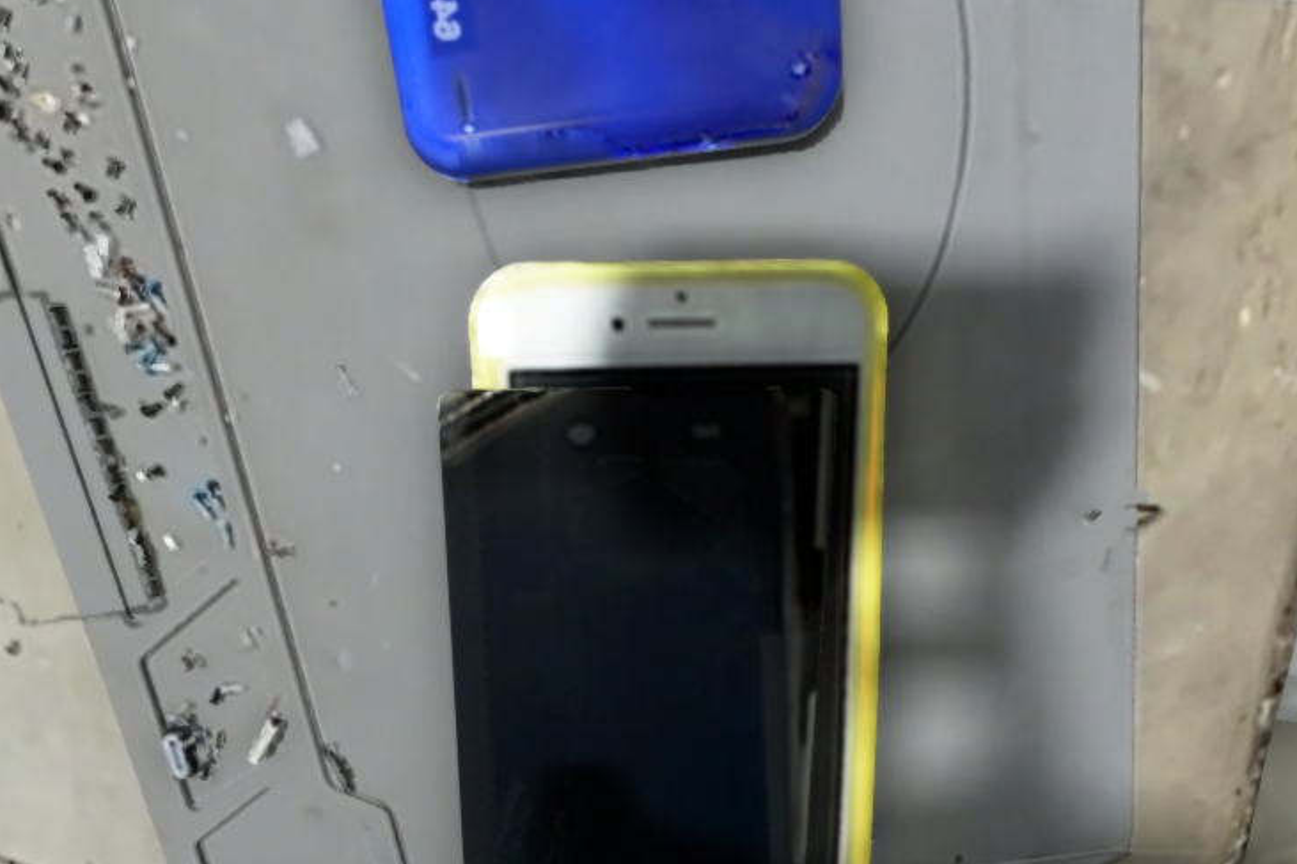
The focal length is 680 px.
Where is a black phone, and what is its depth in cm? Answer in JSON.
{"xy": [581, 524], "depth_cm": 11.9}
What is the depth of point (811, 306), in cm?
11.8
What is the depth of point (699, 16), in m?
0.109
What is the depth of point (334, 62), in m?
0.123
